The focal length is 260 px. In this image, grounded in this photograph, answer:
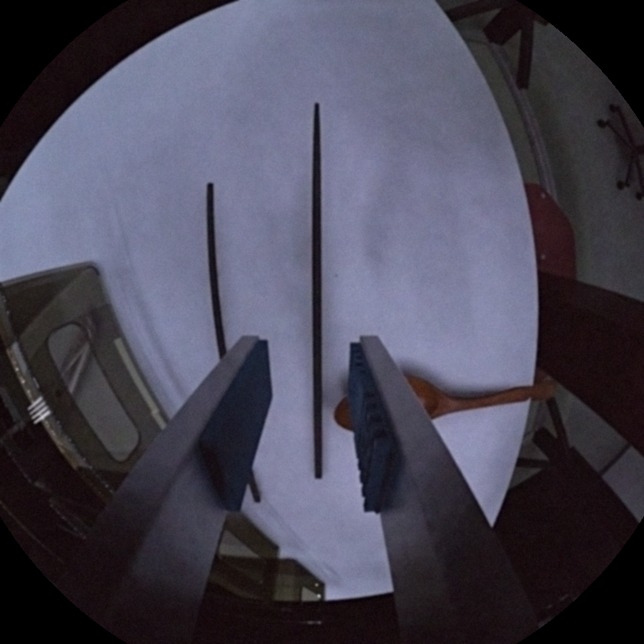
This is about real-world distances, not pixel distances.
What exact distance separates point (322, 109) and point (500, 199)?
0.348 feet

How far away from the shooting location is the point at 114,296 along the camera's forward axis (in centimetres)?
13.1

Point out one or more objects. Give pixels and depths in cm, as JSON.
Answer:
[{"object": "brown wooden spoon", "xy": [440, 405], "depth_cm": 13.9}, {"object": "black chopstick", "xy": [314, 269], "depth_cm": 12.3}]

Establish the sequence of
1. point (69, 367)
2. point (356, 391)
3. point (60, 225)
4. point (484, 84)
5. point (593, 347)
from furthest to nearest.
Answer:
point (593, 347) → point (69, 367) → point (60, 225) → point (484, 84) → point (356, 391)

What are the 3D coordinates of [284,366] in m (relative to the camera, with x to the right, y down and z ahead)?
(-0.021, 0.025, 0.144)

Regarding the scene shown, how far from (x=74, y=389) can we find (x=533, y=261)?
14.08 inches

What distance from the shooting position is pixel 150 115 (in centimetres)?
9.4

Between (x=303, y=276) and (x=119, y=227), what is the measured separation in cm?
12.0

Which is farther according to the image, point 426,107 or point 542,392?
point 542,392

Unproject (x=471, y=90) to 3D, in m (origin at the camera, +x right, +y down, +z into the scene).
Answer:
(0.085, -0.131, 0.087)

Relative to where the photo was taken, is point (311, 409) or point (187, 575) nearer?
point (187, 575)

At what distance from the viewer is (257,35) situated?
0.079 m

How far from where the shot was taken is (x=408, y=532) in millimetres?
25

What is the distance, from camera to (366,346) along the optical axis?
0.233ft

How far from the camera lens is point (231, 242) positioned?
0.401 ft

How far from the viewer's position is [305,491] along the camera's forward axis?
181 mm

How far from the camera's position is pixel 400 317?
133 mm

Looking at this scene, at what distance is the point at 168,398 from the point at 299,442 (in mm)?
97
